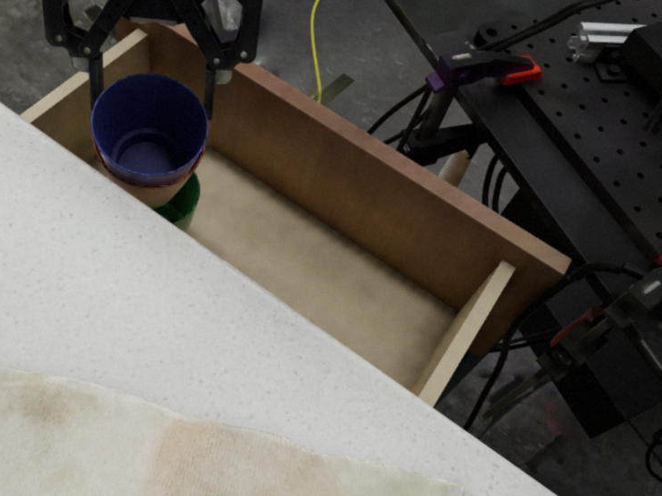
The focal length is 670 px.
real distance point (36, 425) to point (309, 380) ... 15 cm.
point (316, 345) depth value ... 41 cm.
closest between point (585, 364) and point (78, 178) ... Point (78, 178).
